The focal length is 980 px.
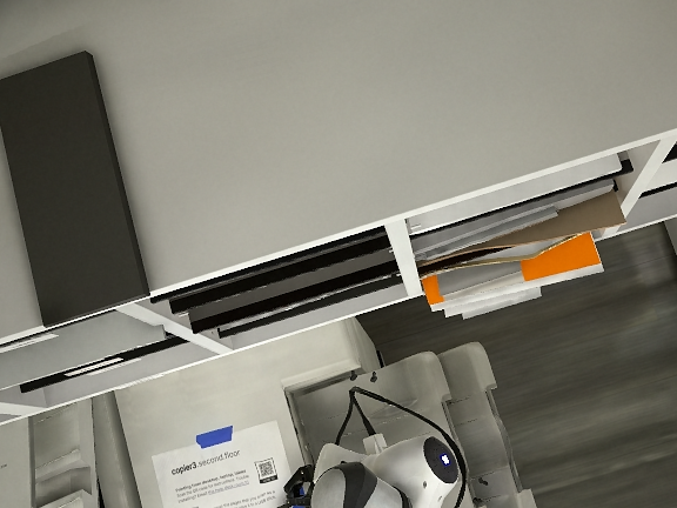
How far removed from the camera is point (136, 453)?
1619 mm

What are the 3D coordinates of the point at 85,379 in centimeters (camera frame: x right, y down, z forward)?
(-31.9, 15.8, 124.1)

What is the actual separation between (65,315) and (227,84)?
243mm

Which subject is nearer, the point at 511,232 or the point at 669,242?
the point at 511,232

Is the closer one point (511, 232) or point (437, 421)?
point (511, 232)

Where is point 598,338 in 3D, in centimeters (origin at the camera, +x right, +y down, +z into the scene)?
(68.1, 22.0, 253.4)

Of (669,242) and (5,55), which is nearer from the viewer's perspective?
(5,55)

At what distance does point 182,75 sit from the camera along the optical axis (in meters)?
0.871

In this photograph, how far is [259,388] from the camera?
1.614m

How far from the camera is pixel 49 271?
2.753 ft

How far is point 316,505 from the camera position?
1.260 m

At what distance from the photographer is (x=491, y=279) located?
1.188 m

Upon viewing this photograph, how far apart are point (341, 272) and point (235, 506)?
0.697 m

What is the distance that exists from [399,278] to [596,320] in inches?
60.27

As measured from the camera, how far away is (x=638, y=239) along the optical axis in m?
2.572

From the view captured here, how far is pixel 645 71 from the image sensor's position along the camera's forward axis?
2.686 feet

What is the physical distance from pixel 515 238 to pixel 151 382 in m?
0.815
